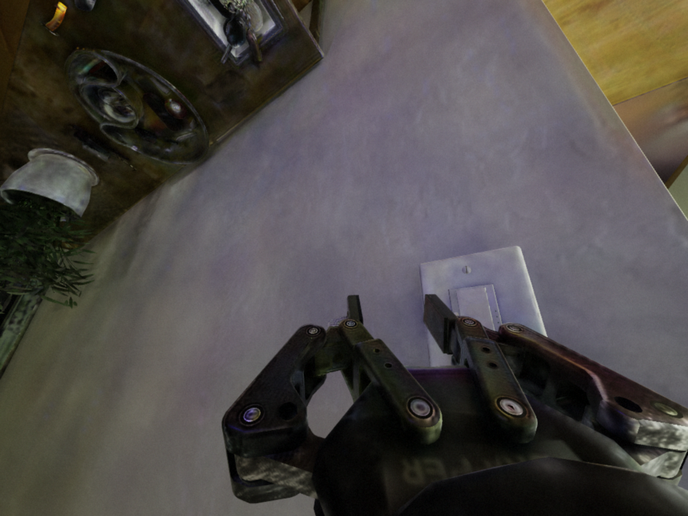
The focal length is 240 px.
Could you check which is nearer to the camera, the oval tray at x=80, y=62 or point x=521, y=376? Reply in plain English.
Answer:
Point x=521, y=376 is the nearer one.
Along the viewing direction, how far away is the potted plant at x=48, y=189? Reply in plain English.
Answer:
I'd estimate 68.9 centimeters.
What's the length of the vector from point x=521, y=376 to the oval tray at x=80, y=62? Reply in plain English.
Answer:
I get 86.7 centimeters.
